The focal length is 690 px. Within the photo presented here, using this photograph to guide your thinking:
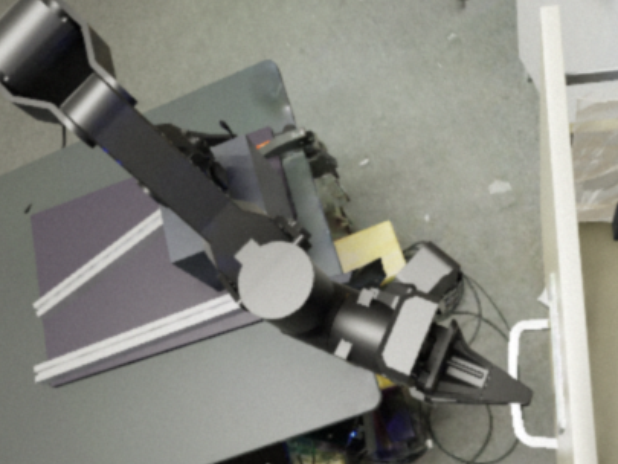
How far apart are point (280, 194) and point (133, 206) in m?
0.275

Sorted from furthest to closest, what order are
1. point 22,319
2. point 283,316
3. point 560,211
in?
point 22,319 > point 283,316 > point 560,211

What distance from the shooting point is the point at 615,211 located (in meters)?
0.582

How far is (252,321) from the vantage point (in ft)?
3.294

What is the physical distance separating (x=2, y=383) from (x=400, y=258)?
894 mm

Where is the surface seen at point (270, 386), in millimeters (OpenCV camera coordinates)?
(-54, 219, 977)

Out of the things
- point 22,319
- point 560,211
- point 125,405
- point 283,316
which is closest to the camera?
point 560,211

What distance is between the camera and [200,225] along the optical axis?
560 mm

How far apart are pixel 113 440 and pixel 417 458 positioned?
805mm

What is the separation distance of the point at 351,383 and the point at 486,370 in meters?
0.456

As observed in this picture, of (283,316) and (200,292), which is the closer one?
(283,316)

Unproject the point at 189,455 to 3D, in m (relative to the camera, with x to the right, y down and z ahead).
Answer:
(-0.168, 0.316, 0.979)

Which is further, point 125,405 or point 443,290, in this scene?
point 125,405

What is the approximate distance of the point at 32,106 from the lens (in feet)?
1.686

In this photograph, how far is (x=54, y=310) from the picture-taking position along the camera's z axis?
1.096 meters

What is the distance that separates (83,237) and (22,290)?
0.140 meters

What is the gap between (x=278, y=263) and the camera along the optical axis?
0.490m

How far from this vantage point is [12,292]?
3.818ft

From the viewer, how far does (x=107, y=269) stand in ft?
3.573

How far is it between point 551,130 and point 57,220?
0.984 m

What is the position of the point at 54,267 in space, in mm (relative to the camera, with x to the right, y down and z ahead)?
(-417, 59, 1140)

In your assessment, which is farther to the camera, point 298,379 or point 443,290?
point 298,379

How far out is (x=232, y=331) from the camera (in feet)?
3.352
